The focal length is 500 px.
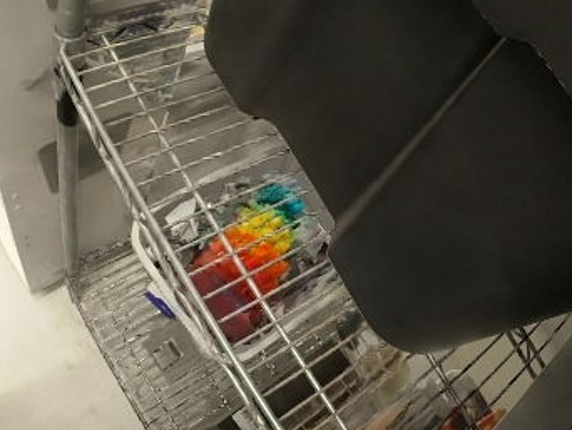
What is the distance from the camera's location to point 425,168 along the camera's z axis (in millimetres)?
263

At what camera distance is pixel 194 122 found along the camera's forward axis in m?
1.26

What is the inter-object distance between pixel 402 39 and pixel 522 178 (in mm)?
110

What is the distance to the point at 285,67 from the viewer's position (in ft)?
1.19

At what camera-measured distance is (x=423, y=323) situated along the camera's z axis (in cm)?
31.7

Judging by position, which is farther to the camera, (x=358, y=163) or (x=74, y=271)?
(x=74, y=271)

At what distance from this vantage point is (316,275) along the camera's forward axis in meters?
0.93

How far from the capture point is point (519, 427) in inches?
12.85

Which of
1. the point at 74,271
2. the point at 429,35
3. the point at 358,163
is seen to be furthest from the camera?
the point at 74,271

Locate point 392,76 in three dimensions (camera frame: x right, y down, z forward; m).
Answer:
(0.063, -0.084, 0.289)

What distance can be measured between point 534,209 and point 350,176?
16.6cm

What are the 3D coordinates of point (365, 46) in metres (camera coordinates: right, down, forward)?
(0.049, -0.105, 0.298)

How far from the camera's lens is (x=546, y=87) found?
18.4 centimetres

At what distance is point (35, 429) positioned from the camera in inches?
31.85

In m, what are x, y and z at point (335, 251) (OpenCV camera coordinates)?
(0.036, 0.027, 0.370)

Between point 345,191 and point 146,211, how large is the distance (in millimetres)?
146

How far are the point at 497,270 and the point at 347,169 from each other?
0.483 ft

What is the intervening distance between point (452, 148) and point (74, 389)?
34.65 inches

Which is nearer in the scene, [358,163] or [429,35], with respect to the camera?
[429,35]

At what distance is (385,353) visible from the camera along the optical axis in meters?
0.93

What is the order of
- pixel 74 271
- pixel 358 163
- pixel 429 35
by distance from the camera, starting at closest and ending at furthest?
pixel 429 35
pixel 358 163
pixel 74 271

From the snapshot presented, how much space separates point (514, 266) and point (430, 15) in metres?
0.14
